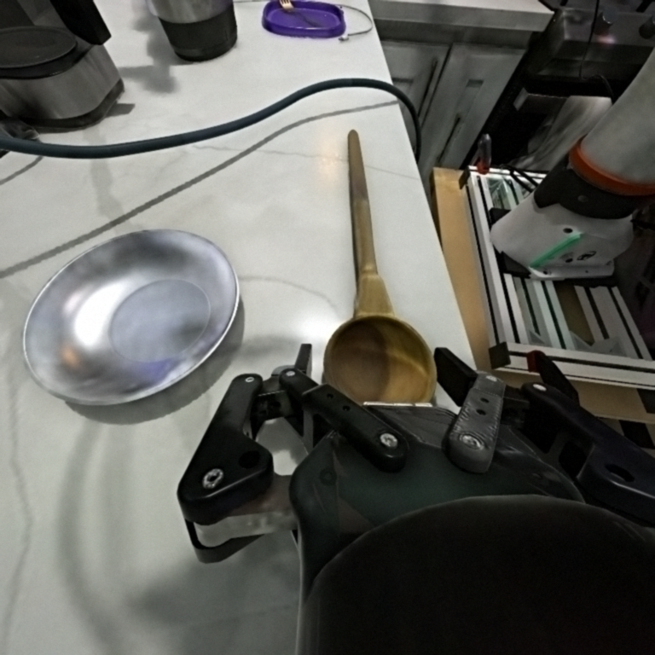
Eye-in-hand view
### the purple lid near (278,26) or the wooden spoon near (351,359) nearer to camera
the wooden spoon

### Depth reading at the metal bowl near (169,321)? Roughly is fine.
about 18 centimetres

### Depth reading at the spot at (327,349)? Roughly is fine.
about 15 centimetres

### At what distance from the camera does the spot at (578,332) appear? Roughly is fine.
about 41 centimetres

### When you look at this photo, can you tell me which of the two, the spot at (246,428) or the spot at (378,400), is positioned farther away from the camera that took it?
the spot at (378,400)

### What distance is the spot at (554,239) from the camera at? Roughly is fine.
about 36 centimetres

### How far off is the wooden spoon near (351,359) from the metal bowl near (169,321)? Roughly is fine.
about 15 centimetres

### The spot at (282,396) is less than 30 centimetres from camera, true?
yes

